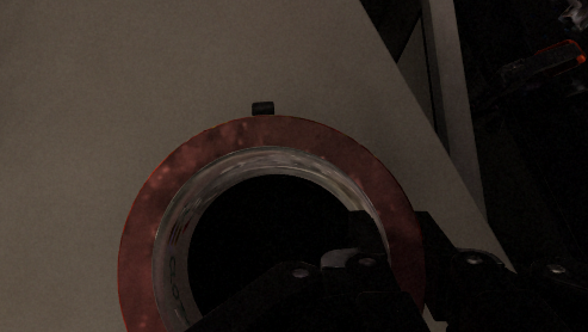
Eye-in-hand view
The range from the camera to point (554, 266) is 11.9 cm.
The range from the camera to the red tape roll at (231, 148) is 15.4 cm.
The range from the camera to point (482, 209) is 36.5 cm.
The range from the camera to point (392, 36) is 63.5 cm.
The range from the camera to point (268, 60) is 32.4 cm.
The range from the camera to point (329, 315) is 11.8 cm.
